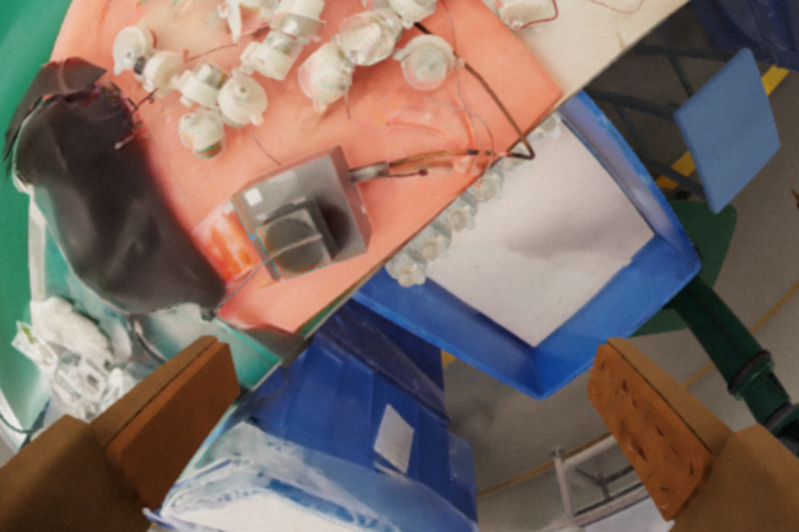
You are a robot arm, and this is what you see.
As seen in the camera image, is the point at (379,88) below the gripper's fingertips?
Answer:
No.
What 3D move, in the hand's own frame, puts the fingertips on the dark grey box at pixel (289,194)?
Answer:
7.8 centimetres to the left, 2.8 centimetres up and 15.1 centimetres forward to reach the dark grey box at pixel (289,194).
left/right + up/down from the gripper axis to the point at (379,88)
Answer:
To line the gripper up with the point at (379,88) in its own frame, it should move 2.4 centimetres to the left and 9.7 centimetres up.
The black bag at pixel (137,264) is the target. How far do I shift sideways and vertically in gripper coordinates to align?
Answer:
The sideways and vertical offset from the gripper's axis to the black bag at pixel (137,264) is 21.6 centimetres to the left and 1.3 centimetres down.
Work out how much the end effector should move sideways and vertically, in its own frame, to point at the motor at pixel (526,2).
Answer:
Aligning the claw with the motor at pixel (526,2) in the end effector's frame takes 6.2 centimetres to the right and 14.5 centimetres up.
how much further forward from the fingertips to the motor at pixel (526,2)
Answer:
12.8 centimetres in the pointing direction.
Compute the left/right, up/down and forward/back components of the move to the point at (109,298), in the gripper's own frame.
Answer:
The fingertips will meet the point at (109,298) after a gripper-frame move of 25.7 centimetres to the left, 4.1 centimetres down and 14.0 centimetres forward.
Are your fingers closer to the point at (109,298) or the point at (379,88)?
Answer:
The point at (379,88) sits closer.
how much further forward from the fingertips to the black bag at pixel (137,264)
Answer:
The black bag at pixel (137,264) is 14.6 centimetres ahead.
